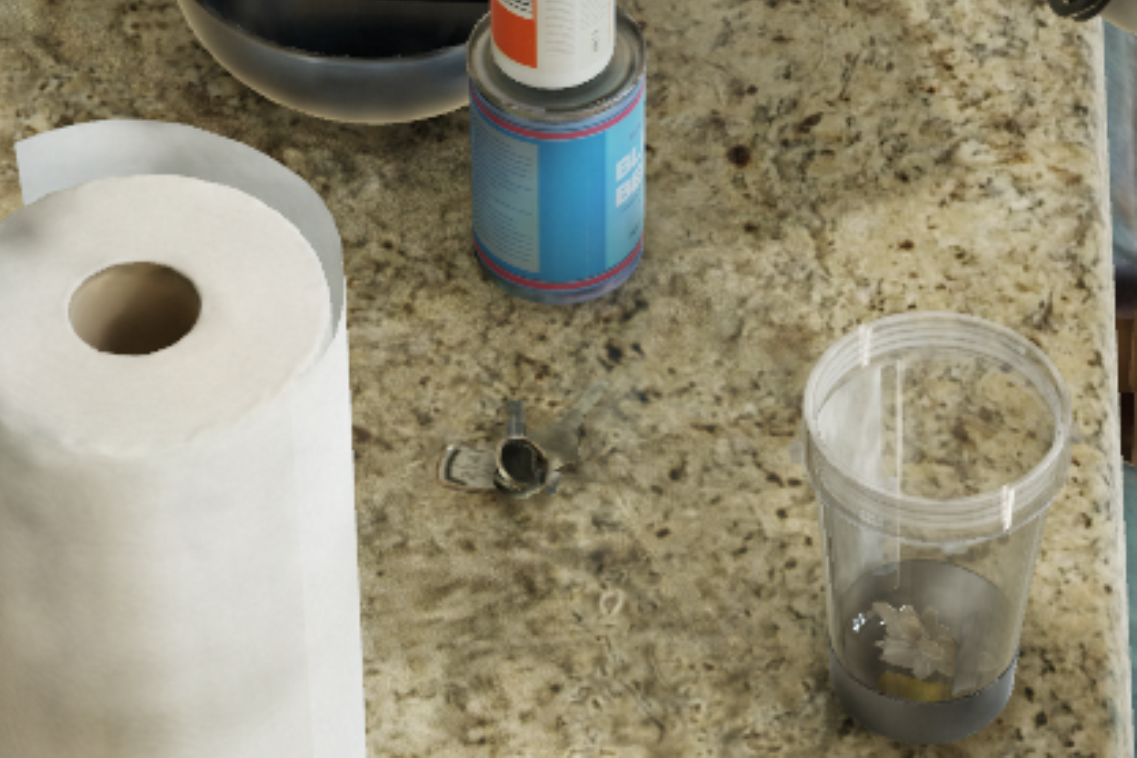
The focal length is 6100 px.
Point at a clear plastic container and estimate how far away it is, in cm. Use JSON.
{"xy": [933, 519], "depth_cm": 227.1}
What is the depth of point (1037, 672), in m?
2.414
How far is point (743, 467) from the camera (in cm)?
249.8
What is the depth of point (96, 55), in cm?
268.7
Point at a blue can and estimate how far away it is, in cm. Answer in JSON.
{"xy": [565, 175], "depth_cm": 251.1}
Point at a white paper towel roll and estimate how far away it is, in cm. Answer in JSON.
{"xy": [170, 470], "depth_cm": 214.1}
